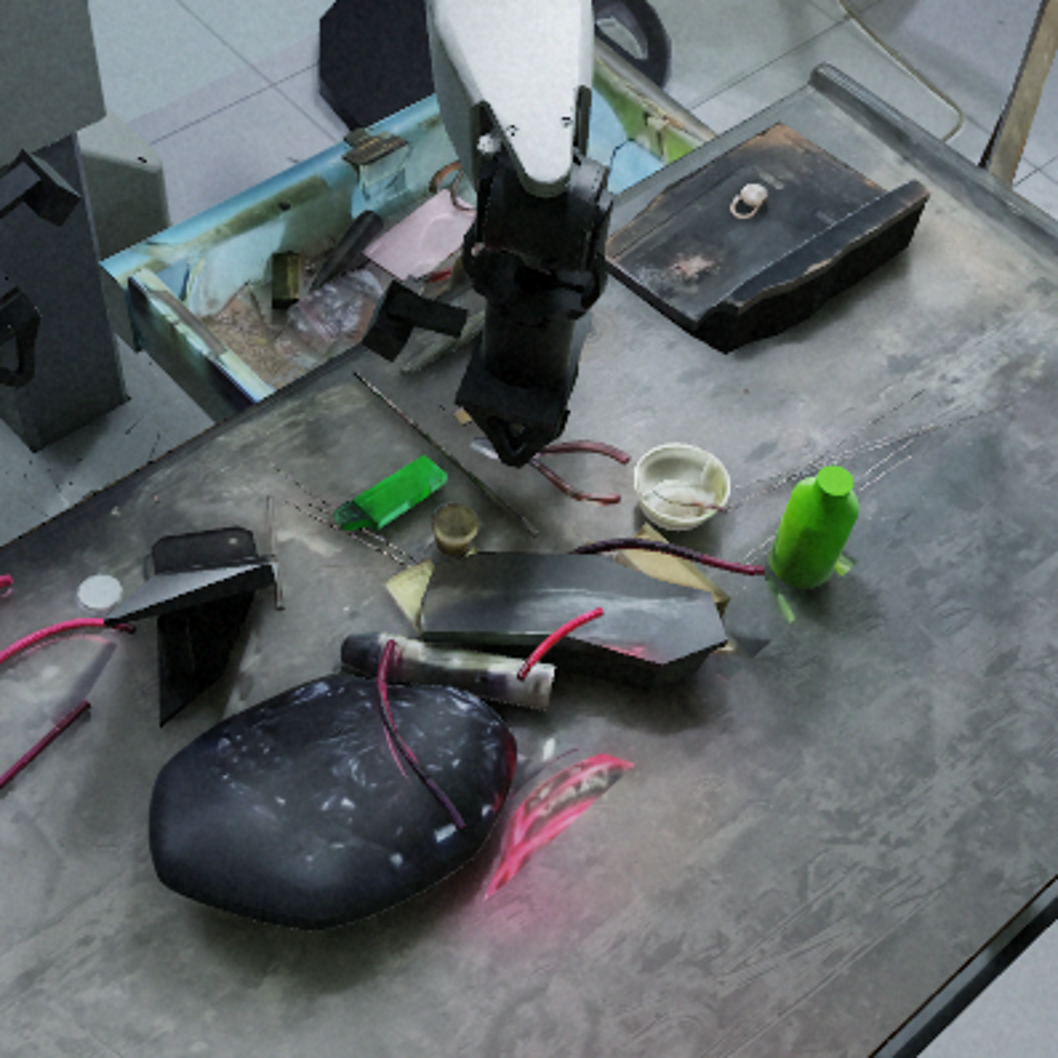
How long does the black bag located at column 307, row 808 measure from end to end? Measure in centimeters.

Approx. 22.8 centimeters

From the black rectangular panel located at column 203, row 630, how far is the black rectangular slab located at column 742, row 281? Measure in centimeters.

Approx. 49.9 centimeters

which one is more distant the black rectangular panel located at column 203, row 630 or the black rectangular slab

The black rectangular slab

Please tell me the depth of the black bag located at column 307, row 808 as seen from the camera. Measure in centimeters.

Approx. 90.4 centimeters

